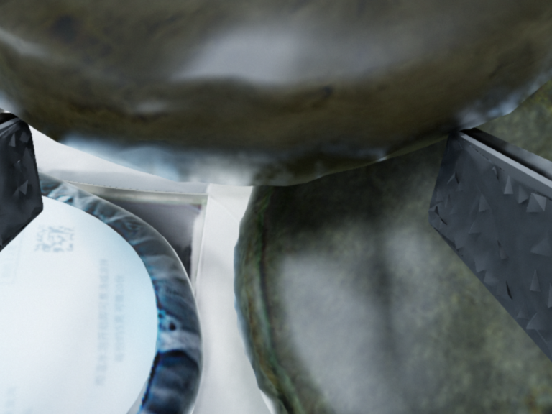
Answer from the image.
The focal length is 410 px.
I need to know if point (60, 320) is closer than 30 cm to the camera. Yes
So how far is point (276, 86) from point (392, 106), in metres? 0.02 m
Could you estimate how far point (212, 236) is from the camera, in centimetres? 26 cm.
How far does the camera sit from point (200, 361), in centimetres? It's about 20 cm away.
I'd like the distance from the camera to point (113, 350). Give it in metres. Estimated at 0.18 m.
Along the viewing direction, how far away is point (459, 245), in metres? Looks like 0.09 m.
